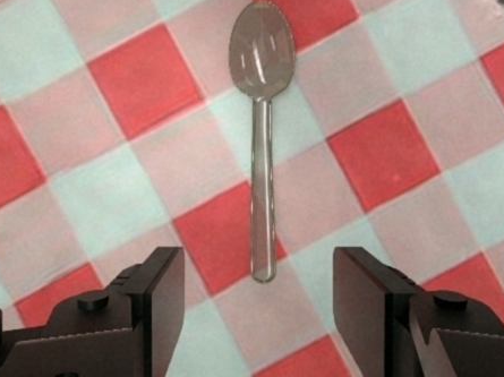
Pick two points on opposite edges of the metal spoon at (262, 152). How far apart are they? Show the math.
Real span ≈ 12.6 cm
Edge pixels: (262, 0), (262, 283)
Span in pixels = 283 − 0 = 283 px
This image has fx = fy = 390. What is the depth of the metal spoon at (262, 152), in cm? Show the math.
Distance from the camera = focal length × real span ÷ span in pixels = 390 × 12.6 ÷ 283 = 17.4 cm
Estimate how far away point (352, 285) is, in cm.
9.0
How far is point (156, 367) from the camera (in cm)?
7.5
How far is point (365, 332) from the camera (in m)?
0.082
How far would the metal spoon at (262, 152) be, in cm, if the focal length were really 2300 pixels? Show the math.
Distance from the camera = focal length × real span ÷ span in pixels = 2300 × 12.6 ÷ 283 = 102.4 cm
